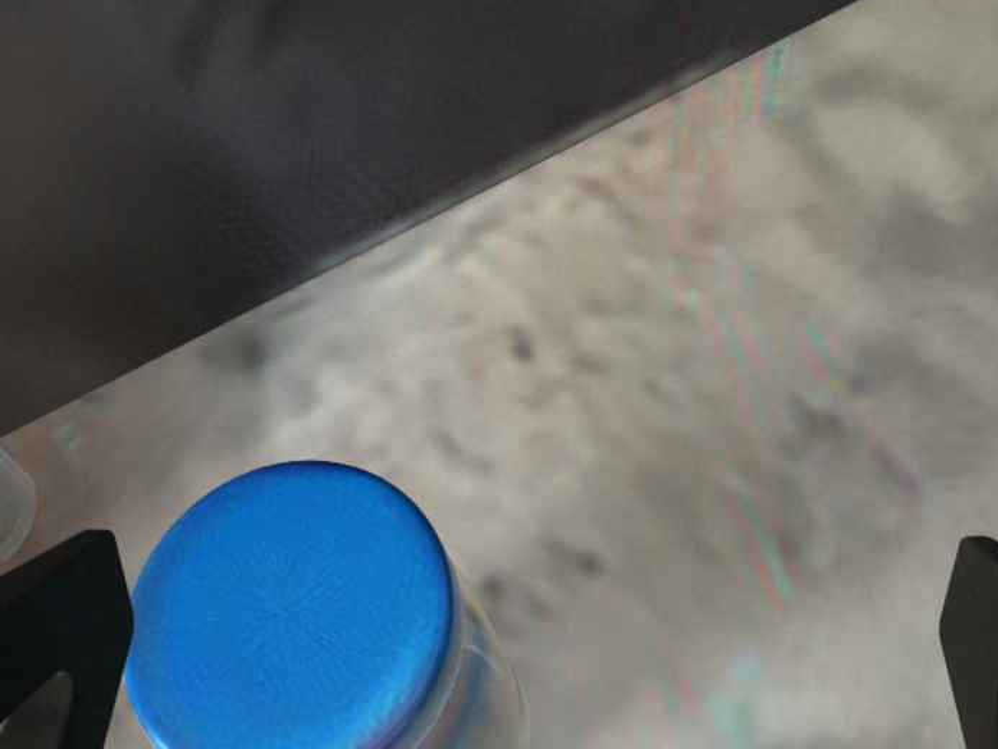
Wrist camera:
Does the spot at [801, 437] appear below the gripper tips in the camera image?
no
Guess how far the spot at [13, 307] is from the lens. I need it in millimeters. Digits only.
328
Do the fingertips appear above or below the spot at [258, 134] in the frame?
below
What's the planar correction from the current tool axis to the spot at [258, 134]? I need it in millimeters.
89 to the left / 29 down
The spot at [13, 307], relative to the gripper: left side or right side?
left
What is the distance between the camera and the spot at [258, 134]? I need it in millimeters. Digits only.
331
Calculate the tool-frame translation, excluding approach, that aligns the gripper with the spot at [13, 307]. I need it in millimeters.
164 to the left / 74 down
